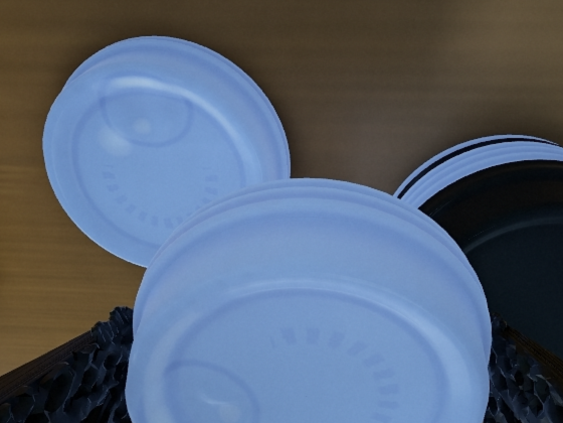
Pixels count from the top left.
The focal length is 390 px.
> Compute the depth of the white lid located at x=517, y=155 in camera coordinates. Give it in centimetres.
10.7 cm.
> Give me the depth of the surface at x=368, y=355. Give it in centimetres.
7.4 cm.
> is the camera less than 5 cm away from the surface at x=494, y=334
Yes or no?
No.
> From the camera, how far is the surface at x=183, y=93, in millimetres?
115 mm.
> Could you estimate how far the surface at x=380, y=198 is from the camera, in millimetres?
77 mm.
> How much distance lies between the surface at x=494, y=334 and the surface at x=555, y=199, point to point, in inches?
1.5 in.
